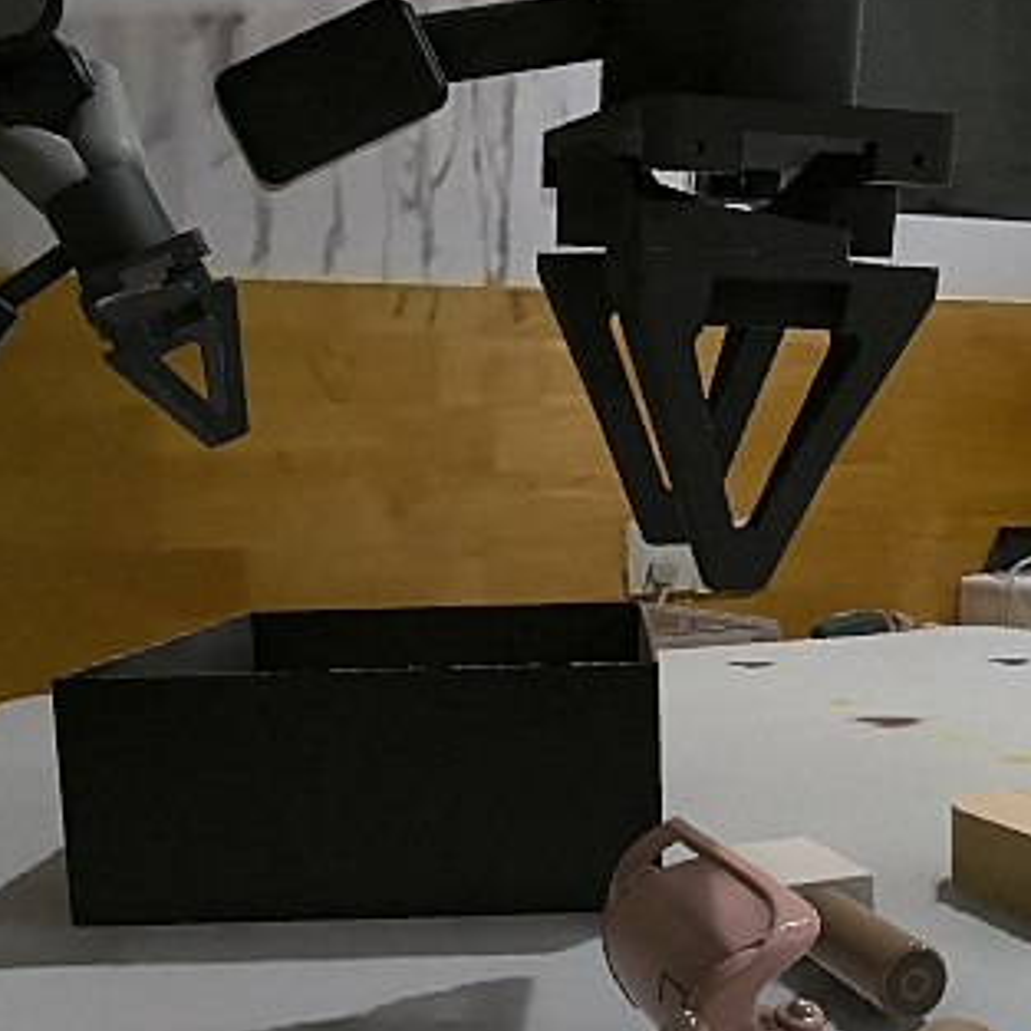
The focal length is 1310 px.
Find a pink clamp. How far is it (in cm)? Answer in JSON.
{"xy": [732, 914], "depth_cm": 24.1}
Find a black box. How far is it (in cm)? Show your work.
Pixel: (360, 752)
Edges: (59, 772), (661, 755)
Span in the image = √((661 - 59)² + (772 - 755)²) = 602 px
Real span ≈ 16.3 cm
Depth = focal length × real span / span in the image = 1310 × 16.3 / 602 = 35.5 cm
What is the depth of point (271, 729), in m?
0.353
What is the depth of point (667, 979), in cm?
24.4
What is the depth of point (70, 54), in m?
0.682
